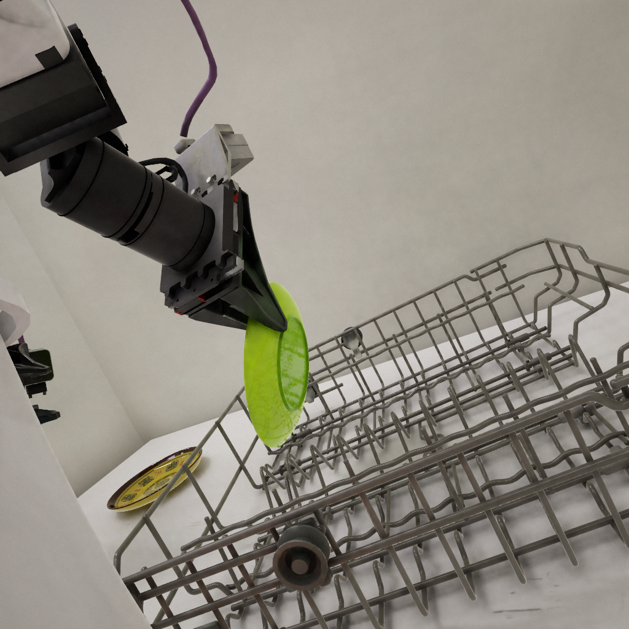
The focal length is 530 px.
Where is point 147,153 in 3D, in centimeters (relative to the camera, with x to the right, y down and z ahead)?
(-29.0, -28.0, 92.3)

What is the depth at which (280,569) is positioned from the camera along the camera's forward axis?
281mm

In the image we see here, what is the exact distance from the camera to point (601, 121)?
65.5 centimetres

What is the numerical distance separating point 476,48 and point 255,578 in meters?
0.663

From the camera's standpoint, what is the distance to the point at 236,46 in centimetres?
80.3

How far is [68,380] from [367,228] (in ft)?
2.234

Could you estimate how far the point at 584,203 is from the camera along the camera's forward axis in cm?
68.8

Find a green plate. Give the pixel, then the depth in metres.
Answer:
(288, 365), 0.478 metres

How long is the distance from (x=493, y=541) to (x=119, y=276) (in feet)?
2.884

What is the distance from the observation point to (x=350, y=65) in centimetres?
74.9

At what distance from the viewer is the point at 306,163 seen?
81.8cm

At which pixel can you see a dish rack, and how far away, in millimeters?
(295, 545), 275 millimeters

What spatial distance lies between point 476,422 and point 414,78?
1.557 ft

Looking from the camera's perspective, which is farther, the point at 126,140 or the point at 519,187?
the point at 126,140

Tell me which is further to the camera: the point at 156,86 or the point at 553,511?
the point at 156,86

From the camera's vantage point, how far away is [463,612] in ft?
0.993

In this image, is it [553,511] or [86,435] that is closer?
[553,511]

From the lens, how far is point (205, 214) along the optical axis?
396 millimetres

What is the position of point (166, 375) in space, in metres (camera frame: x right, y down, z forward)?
(-0.300, 0.123, 1.071)
